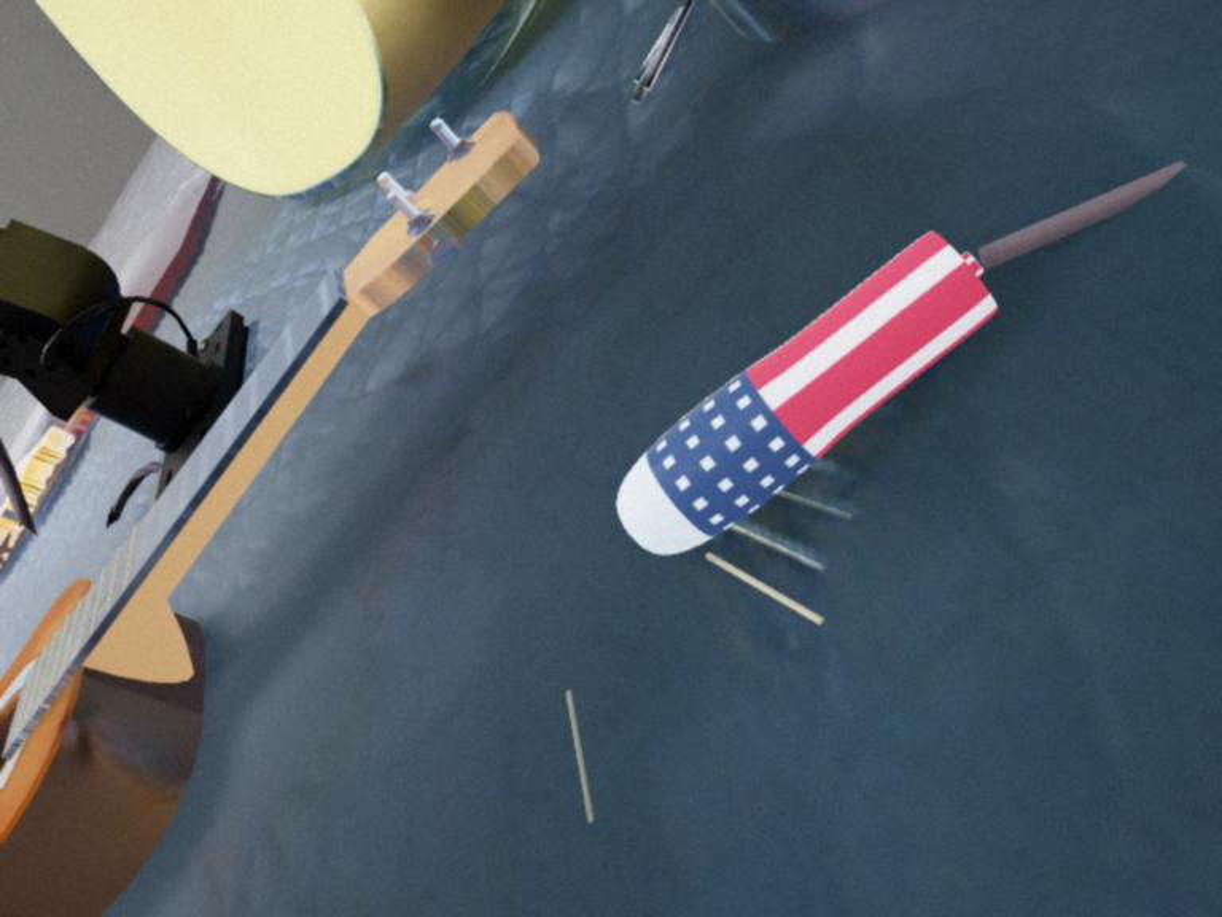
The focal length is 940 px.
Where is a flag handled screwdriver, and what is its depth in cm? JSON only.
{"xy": [754, 432], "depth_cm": 21.5}
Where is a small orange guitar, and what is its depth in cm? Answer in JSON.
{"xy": [120, 788], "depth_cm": 38.9}
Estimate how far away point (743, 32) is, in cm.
35.0
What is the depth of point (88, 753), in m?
0.383
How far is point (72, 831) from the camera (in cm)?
38.1
